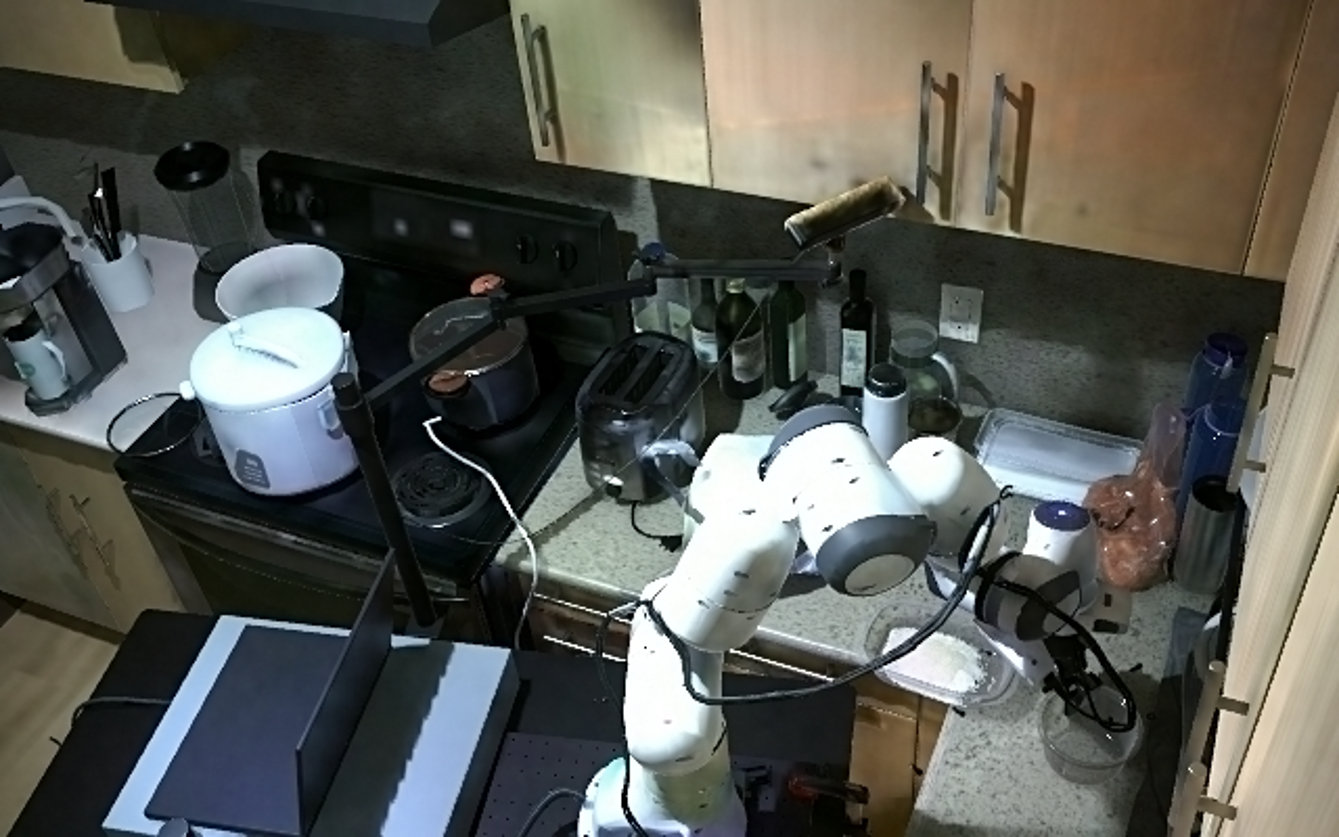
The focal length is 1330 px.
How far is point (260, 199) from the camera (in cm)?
264.8
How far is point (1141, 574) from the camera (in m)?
2.044
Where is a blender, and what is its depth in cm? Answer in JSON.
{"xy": [212, 231], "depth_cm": 267.1}
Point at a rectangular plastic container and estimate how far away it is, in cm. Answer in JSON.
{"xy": [1045, 444], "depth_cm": 230.5}
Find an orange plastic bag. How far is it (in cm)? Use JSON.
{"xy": [1149, 536], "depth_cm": 205.8}
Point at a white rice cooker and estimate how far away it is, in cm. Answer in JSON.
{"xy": [237, 383], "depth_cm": 215.5}
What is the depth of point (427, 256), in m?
2.534
